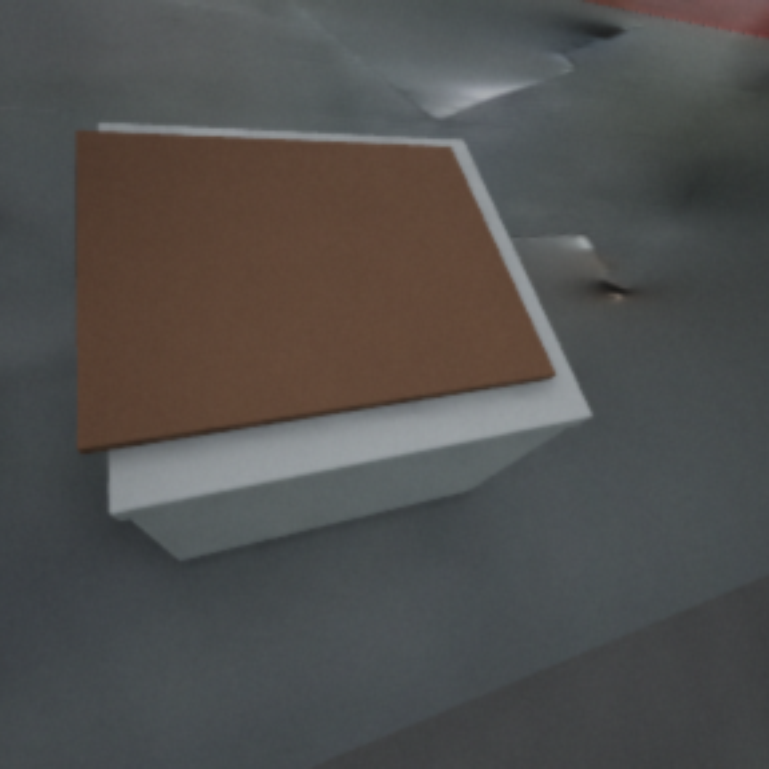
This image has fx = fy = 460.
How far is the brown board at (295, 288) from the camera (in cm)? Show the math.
Physical size ≈ 59.3 cm
Opposite edges: (77, 292), (514, 285)
Size in pixels = √((514 − 77)² + (292 − 285)²) = 437 px
Depth = focal length × physical size ÷ size in pixels = 460 × 59.3 ÷ 437 = 62.4 cm
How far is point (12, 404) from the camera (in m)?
0.896
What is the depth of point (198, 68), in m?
1.491
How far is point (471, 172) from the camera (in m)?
0.865
